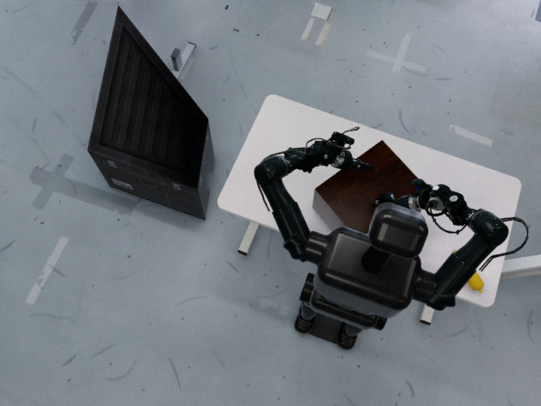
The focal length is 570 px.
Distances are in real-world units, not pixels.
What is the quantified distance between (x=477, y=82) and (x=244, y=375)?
222.7 centimetres

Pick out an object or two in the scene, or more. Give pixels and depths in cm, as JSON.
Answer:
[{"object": "crate", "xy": [172, 147], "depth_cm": 280.0}]

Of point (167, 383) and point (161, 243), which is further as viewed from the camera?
point (161, 243)

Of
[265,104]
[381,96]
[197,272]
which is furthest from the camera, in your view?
[381,96]

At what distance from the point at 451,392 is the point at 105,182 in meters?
2.149

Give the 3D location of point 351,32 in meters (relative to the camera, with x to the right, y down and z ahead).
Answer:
(0.517, -1.080, 3.622)

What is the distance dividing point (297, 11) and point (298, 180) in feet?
5.548

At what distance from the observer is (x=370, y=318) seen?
2165mm

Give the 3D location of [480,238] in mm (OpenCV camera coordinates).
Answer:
(629, 107, 1711)

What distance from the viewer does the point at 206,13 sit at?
3.656 m

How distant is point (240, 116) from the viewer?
11.105ft

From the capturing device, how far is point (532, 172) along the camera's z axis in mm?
3289

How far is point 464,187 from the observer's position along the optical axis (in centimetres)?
242.5

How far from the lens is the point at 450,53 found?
3580 millimetres

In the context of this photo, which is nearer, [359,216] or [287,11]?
[359,216]

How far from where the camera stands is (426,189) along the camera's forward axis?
1.966 meters

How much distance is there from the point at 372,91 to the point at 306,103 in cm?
41.6

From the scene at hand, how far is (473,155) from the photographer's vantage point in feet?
10.895
